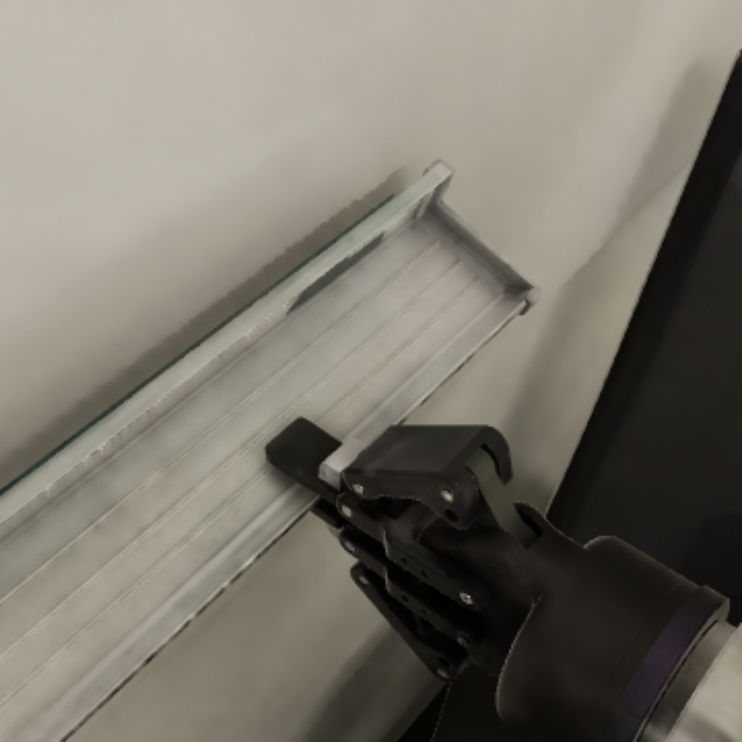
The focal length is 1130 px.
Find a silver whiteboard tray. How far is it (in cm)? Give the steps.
Position in the image: (198, 477)
Endpoints: (121, 399), (248, 568)
Size in pixels = sqrt((248 - 121)^2 + (568 - 399)^2) = 211 px
Physical size: about 7.4 cm
Depth = focal length * physical size / size in pixels = 1130 * 7.4 / 211 = 39.6 cm
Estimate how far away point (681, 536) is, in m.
1.000
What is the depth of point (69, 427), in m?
0.422
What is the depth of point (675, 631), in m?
0.347
